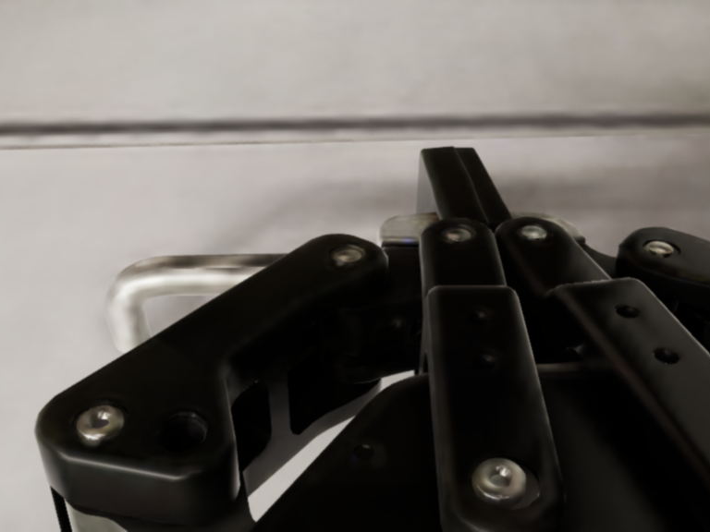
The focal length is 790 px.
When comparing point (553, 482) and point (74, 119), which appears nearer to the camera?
point (553, 482)

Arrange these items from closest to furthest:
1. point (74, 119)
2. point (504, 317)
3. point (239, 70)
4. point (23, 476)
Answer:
point (504, 317) → point (23, 476) → point (74, 119) → point (239, 70)

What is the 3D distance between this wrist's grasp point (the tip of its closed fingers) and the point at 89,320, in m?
0.091

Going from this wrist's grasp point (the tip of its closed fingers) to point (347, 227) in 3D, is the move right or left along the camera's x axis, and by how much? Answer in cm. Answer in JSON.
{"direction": "left", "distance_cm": 2.1}

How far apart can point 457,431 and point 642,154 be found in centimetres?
18.2

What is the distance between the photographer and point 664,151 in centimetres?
24.1

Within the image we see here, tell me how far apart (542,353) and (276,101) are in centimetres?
16.7

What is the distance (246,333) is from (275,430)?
18 millimetres

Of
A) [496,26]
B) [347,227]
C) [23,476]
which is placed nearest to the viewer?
[23,476]

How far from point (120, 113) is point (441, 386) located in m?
0.194

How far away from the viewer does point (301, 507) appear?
3.22 inches

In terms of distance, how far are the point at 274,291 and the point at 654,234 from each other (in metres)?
0.062

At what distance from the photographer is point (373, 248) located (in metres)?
0.123

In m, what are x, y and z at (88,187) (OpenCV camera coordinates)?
(-0.076, -0.023, 0.222)

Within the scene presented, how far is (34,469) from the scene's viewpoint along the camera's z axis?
16.3 cm

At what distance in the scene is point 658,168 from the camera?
23.6 cm

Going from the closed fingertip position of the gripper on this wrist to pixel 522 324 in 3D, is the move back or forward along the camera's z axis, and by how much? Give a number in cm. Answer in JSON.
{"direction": "back", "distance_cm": 7.4}

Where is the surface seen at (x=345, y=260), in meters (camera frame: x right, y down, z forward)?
(-0.002, -0.001, 0.121)

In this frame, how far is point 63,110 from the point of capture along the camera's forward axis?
252mm

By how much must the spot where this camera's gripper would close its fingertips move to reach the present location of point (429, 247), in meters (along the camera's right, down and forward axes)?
(-0.008, 0.014, -0.049)

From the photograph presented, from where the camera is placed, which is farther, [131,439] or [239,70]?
[239,70]

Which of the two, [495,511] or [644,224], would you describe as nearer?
[495,511]

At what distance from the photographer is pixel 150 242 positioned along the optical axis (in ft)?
0.685

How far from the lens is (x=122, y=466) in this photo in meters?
0.084

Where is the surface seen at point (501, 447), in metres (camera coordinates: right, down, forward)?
(0.015, 0.018, 0.081)

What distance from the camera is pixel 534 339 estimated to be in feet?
0.384

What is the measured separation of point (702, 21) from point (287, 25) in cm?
15.3
